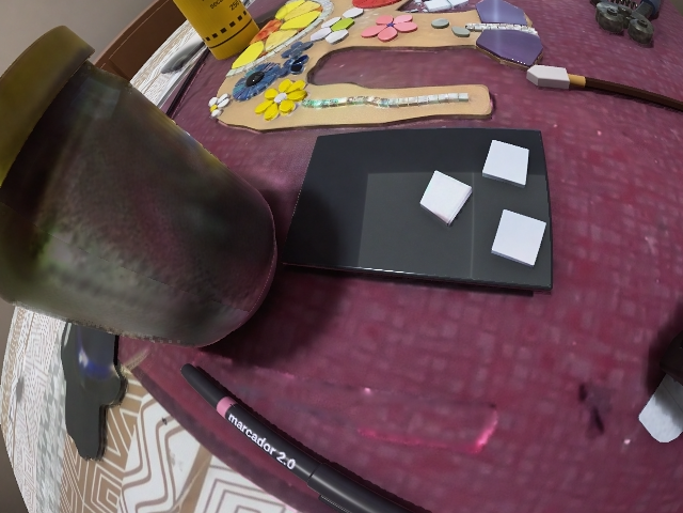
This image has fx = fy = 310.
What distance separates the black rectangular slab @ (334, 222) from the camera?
0.14 meters.
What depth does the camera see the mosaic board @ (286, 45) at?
0.24 meters from the camera.
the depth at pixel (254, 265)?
Roughly 0.13 meters from the viewpoint.
